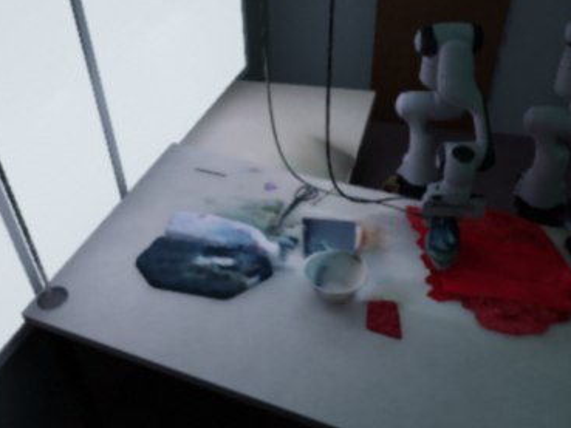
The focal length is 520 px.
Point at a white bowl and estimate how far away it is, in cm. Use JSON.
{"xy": [330, 266], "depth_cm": 172.9}
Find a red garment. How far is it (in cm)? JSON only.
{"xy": [494, 247], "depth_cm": 182.8}
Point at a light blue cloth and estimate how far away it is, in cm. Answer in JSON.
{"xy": [206, 230], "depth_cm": 194.3}
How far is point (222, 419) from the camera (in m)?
2.14
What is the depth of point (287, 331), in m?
1.58
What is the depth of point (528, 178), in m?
1.99
